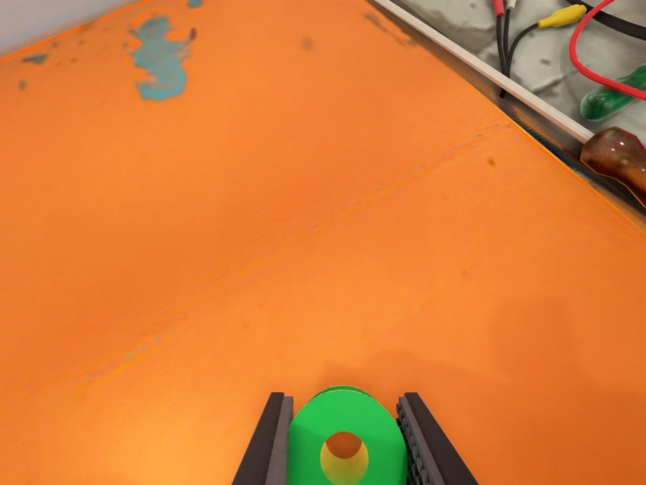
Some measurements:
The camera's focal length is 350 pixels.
For the red handled screwdriver at column 602, row 155 and point column 349, row 400, how much farther from the camera is the first, in centimetres? approx. 7.9 centimetres
For the black cable at column 624, row 24 and the green rod at column 610, row 98, how much farther from the camera is the first, in centimetres? approx. 3.2 centimetres
For point column 485, row 71 and point column 266, row 415, how much farther from the camera is the first, in centimetres? approx. 11.2 centimetres
For point column 642, row 177 and point column 350, row 427, how much farther from the camera is the first, in centimetres? approx. 7.6 centimetres
How far does the red handled screwdriver at column 602, row 155 sit from the green rod at column 610, row 98, in centimetres? approx. 3.7 centimetres
